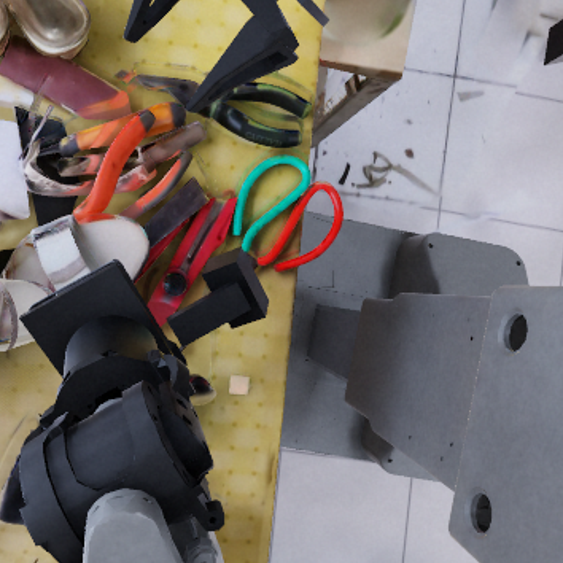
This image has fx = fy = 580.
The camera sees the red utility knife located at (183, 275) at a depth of 22.9 inches.
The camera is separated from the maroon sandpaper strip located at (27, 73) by 22.0 inches.
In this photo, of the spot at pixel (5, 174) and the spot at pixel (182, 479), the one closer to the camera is the spot at pixel (182, 479).
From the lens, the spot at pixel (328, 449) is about 48.8 inches away.
